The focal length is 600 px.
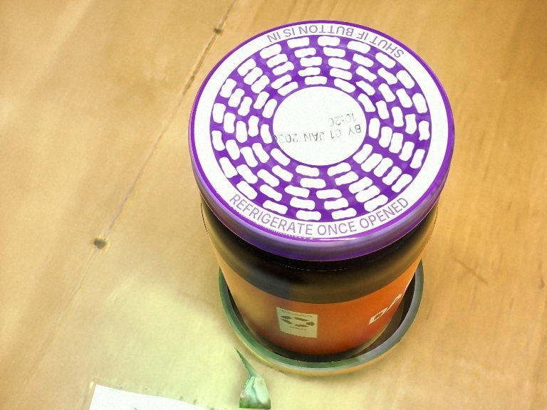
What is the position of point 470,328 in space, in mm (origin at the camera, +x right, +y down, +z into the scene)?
(84, 52, 255)

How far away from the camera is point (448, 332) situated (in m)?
0.254

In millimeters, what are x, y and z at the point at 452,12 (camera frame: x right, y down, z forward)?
(98, -106, 329)

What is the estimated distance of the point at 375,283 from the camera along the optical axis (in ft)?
0.532

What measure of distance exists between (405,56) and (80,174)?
19.4cm

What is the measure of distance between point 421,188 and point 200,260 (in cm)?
15.5

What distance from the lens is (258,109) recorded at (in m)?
0.152

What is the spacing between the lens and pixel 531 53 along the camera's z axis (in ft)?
1.030

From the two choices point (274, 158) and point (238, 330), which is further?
point (238, 330)

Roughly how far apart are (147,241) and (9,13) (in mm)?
171

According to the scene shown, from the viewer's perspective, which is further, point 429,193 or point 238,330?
point 238,330

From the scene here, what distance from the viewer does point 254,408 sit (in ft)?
0.805

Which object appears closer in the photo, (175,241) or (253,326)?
(253,326)

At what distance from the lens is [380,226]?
13.5cm

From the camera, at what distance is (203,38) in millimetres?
330

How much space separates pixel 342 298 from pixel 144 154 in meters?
0.168

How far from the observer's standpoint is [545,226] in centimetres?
27.2
